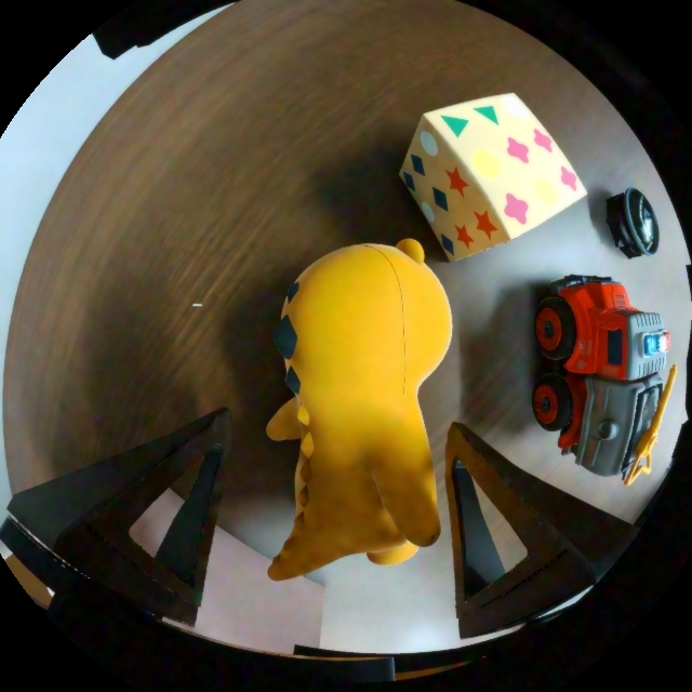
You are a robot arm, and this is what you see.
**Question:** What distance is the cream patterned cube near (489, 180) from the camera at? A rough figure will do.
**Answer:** 8 cm

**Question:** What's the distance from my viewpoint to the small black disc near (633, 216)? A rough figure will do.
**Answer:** 10 cm

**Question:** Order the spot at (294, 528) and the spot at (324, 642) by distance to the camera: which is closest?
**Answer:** The spot at (294, 528)

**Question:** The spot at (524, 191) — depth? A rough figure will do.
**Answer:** 7 cm

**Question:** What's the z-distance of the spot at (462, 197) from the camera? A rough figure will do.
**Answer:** 9 cm

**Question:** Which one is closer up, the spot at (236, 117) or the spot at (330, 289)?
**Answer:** The spot at (330, 289)

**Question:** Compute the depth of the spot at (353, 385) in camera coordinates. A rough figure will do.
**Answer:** 8 cm

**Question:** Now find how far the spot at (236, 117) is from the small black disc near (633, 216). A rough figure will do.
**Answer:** 27 cm

